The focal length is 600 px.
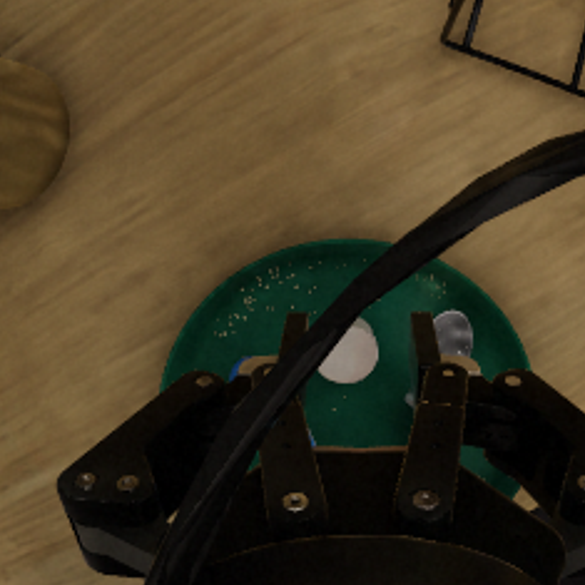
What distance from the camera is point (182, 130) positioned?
11.39 inches

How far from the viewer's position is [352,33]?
27.7 cm

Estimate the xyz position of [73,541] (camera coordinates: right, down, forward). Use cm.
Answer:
(-13.3, 14.9, 32.7)

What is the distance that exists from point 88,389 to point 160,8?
0.665 feet

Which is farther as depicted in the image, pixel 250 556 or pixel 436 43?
pixel 436 43

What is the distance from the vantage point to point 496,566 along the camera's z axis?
7.8 cm

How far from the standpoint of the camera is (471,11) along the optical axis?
0.270m

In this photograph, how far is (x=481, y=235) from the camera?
28.6 cm

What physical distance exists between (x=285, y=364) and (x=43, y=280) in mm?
267

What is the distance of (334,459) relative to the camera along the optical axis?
136mm

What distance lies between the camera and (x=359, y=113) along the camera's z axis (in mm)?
282

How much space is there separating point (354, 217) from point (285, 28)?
0.101m

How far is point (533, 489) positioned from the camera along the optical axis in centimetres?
14.6

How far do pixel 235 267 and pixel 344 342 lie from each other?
0.069 meters

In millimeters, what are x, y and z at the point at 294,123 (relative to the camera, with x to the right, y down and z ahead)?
(1, -82, 285)

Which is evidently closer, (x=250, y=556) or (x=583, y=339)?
(x=250, y=556)

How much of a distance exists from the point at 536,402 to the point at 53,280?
250 mm

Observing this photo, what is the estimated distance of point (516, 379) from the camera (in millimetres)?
155

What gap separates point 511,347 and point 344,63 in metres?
0.161

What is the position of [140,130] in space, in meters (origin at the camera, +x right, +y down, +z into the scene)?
(-0.078, -0.080, 0.291)
